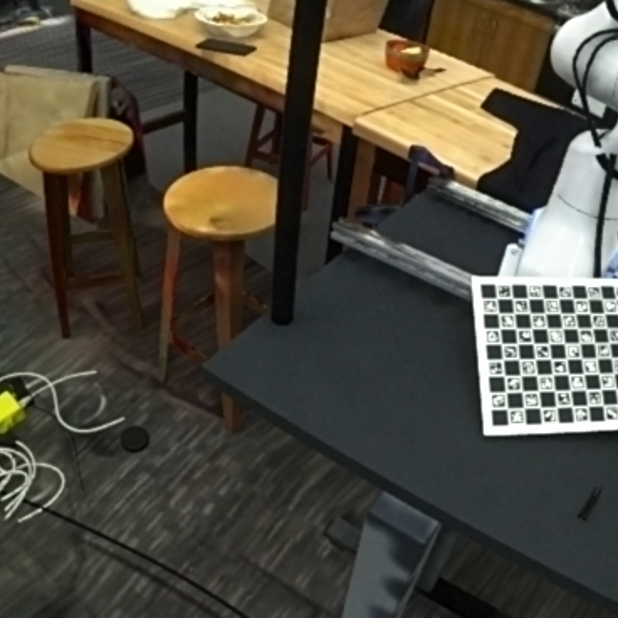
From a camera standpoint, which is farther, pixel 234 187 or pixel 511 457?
pixel 234 187

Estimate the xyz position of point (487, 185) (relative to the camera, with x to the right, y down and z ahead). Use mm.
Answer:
(337, -241, 1148)

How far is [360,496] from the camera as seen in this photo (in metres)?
1.753

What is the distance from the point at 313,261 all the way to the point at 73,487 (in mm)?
1335

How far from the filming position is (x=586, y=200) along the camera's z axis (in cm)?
76.6

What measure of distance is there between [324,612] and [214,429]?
0.671 metres

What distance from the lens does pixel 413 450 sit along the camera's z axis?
2.159 feet

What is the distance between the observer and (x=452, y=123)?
1356 mm

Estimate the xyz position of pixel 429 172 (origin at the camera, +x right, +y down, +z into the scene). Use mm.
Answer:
(244, -287, 1264)

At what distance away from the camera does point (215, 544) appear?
1606 millimetres

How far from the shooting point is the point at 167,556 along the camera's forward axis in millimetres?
1567

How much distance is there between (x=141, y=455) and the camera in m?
1.807

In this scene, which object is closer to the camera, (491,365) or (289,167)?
(289,167)

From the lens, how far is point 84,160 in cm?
173.5

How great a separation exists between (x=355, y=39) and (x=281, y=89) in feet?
1.487

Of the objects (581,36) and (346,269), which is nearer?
(581,36)

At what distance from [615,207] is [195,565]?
1350mm

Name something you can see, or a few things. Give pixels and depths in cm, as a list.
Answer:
- marker board (581, 328): 71.4 cm
- stool (88, 148): 179.1 cm
